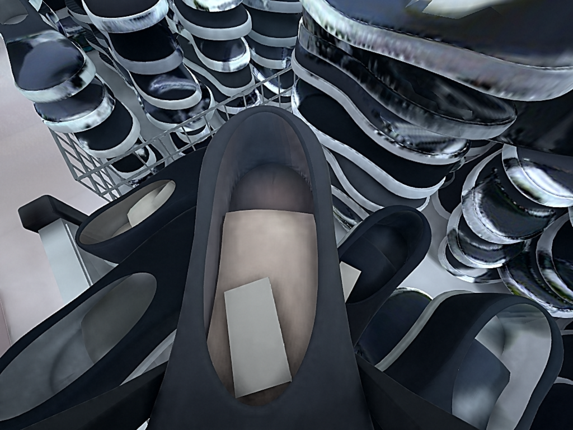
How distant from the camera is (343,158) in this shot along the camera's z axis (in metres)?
0.309

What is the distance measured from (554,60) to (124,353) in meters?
0.309

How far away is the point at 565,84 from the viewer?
0.411 ft

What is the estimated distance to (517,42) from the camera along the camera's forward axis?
12.5 centimetres

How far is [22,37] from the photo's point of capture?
276mm

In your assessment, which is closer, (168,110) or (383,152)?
(383,152)

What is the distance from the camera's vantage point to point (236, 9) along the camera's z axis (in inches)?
13.24

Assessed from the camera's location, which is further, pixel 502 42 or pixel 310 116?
pixel 310 116

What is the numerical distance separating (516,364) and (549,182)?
17.5 centimetres

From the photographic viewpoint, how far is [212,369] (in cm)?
6.0

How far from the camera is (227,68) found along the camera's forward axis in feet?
1.229

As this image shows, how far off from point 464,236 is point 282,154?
0.974 feet

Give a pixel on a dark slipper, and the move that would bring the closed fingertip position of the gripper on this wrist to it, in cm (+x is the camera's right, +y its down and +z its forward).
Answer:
[47,53], offset (-29.0, -26.1, 18.3)

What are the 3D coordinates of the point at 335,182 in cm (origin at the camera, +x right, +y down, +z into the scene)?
(8.0, -5.3, 35.4)

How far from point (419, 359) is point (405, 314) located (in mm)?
104

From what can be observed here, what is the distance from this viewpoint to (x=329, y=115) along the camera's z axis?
0.275m

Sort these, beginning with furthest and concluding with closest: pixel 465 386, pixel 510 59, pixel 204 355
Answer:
1. pixel 465 386
2. pixel 510 59
3. pixel 204 355

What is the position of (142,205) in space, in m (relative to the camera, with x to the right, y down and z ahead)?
(-0.173, -0.012, 0.260)
